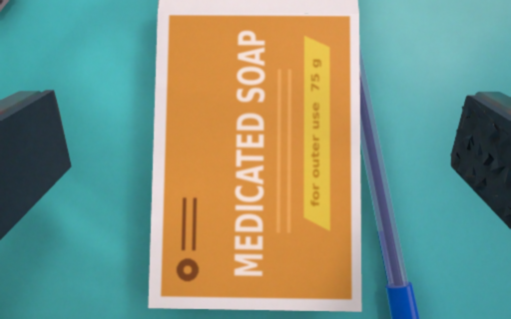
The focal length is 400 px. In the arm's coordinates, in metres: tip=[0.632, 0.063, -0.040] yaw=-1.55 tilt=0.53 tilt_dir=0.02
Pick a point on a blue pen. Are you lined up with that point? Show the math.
Blue pen: at (379, 202)
Going straight down, the gripper lands at: (257, 138)
Offset right in the picture ≈ 0.041 m
Offset up in the picture ≈ -0.019 m
Picture right, in the arm's axes = (cos(yaw), sin(yaw)) = (cos(-1.55), sin(-1.55)) = (0.021, -1.000)
Picture up, in the arm's axes = (-sin(yaw), cos(yaw)) = (1.000, 0.021)
Move = offset right * picture right + offset up * picture up = 0.041 * (0.021, -1.000) + (-0.019) * (1.000, 0.021) = (-0.018, -0.041) m
New position = tip + move = (0.632, 0.063) + (-0.018, -0.041) = (0.614, 0.022) m
Length of the move = sqrt((-0.018)^2 + (-0.041)^2) = 0.045 m
Lined up (within 0.02 m)? 0.045 >= 0.02, so no
